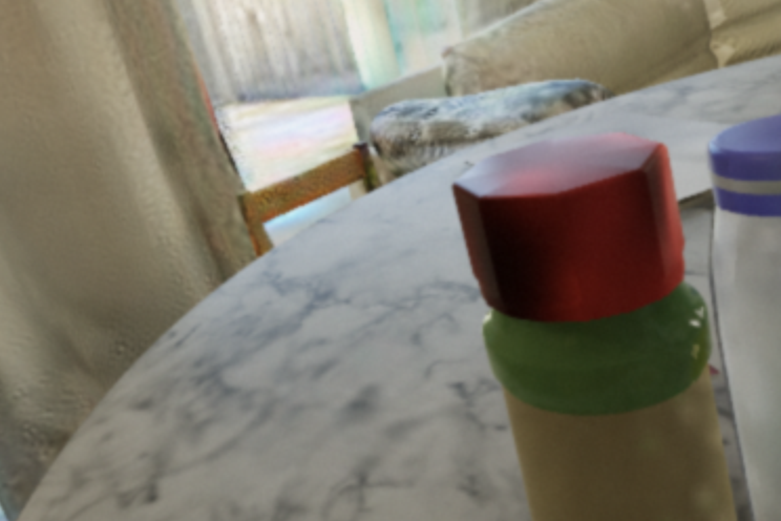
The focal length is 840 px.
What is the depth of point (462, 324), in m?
0.448
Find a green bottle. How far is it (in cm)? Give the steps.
Pixel: (628, 477)
Edges: (521, 466), (719, 433)
Size in pixels = √((719 - 521)² + (466 - 433)²) = 201 px
True size ≈ 2.2 cm
Distance = focal length × true size / size in pixels = 840 × 2.2 / 201 = 9.2 cm
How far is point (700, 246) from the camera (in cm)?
45.8
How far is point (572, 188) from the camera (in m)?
0.085
